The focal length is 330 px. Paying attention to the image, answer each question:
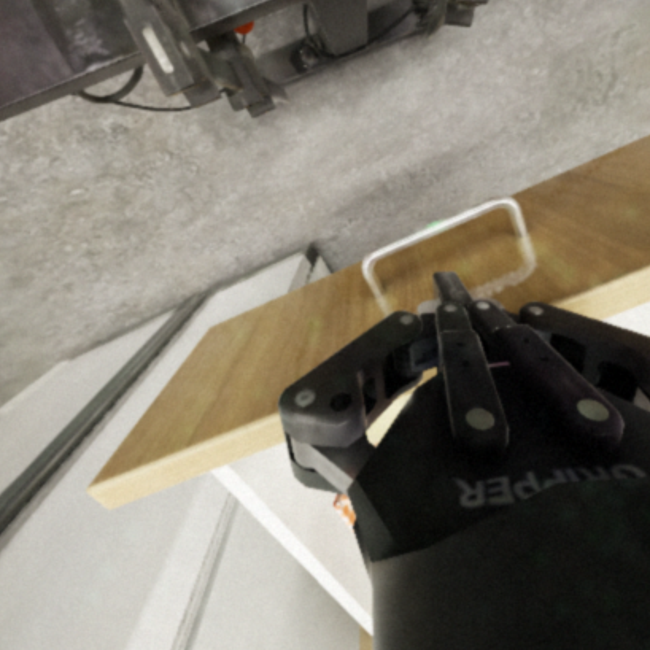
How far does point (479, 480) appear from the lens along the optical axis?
71mm

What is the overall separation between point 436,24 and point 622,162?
215 mm

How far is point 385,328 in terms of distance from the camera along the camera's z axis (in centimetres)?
11.9

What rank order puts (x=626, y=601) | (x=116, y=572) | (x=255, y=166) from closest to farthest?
(x=626, y=601), (x=116, y=572), (x=255, y=166)

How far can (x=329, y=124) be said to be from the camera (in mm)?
801

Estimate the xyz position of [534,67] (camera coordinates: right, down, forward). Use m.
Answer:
(0.545, -0.672, 0.638)

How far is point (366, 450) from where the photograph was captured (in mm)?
91

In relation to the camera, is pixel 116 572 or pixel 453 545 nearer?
pixel 453 545

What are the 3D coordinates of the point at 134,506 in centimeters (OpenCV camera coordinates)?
(-18.1, 16.7, 43.7)

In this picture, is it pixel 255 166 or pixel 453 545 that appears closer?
pixel 453 545

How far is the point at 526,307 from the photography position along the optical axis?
11.4 cm

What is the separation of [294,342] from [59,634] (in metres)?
0.31

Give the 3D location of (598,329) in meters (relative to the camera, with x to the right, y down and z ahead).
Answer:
(0.091, 0.000, 0.096)

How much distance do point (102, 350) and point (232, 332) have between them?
0.92 metres

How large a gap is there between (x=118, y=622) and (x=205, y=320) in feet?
1.86

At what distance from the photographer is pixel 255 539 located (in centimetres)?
44.2

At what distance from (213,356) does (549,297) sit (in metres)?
0.24

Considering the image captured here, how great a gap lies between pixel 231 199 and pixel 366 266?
87.5 cm

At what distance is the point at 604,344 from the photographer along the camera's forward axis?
0.09 meters

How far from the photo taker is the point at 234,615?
394mm

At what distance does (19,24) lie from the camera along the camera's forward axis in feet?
0.60

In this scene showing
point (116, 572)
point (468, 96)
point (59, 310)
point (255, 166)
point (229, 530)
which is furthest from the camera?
point (59, 310)

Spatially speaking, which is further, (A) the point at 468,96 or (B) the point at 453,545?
(A) the point at 468,96
